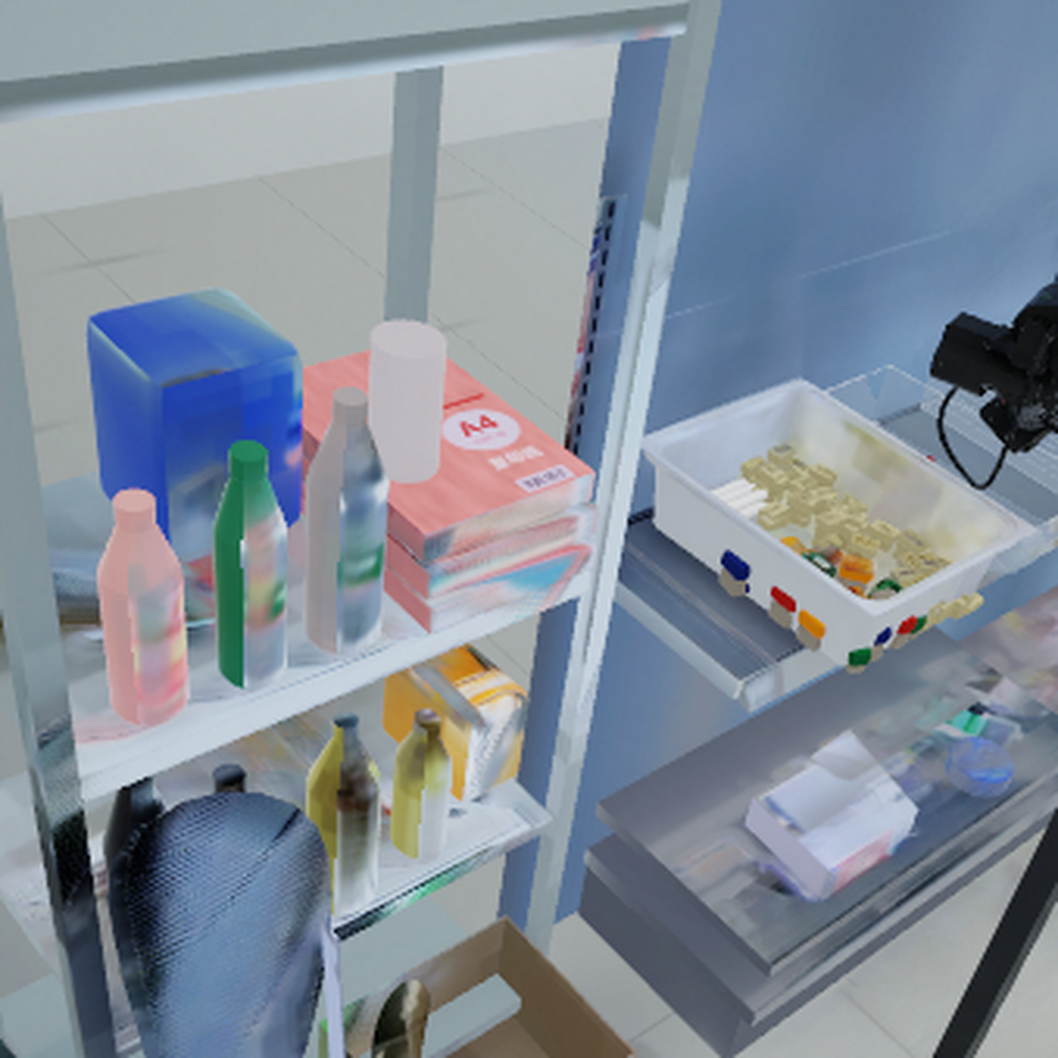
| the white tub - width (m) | 0.36 |
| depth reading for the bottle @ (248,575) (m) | 1.22 |
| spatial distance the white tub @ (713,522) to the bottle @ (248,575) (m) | 0.55 |
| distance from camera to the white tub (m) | 1.60 |
